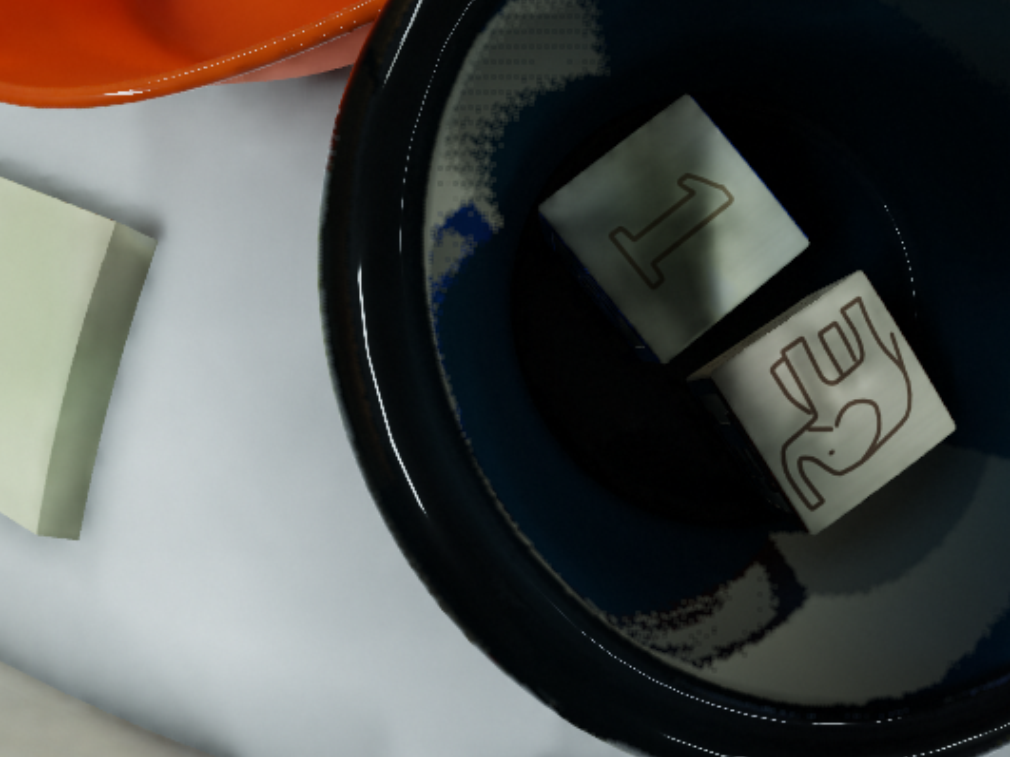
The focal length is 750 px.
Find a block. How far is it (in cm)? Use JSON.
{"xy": [670, 244], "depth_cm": 10.7}
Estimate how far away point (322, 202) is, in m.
0.061
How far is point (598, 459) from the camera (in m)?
0.136
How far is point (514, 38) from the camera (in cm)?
7.1
